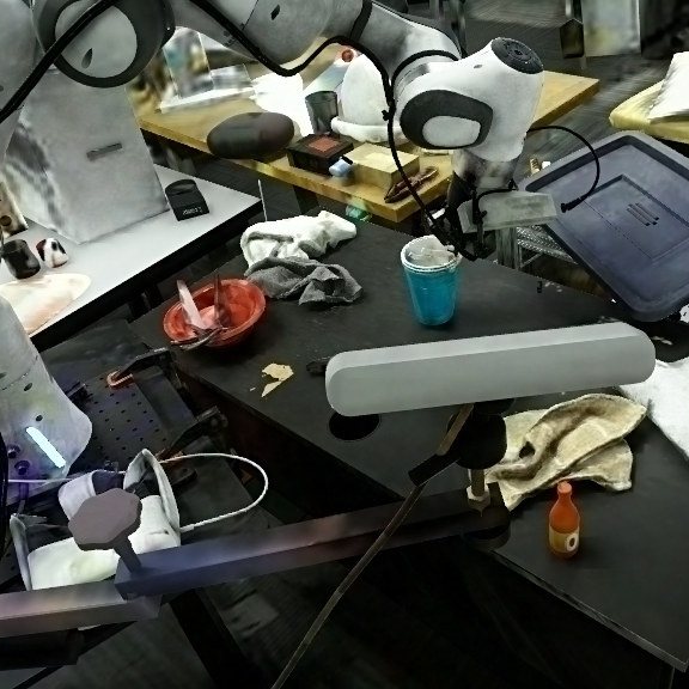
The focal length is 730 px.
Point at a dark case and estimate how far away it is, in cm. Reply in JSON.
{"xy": [227, 141], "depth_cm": 171.3}
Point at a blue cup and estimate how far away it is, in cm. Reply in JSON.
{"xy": [438, 299], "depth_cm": 114.3}
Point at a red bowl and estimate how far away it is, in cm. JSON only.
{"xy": [243, 313], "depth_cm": 124.8}
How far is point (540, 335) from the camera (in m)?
0.391
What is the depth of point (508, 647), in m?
1.000
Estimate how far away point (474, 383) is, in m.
0.376
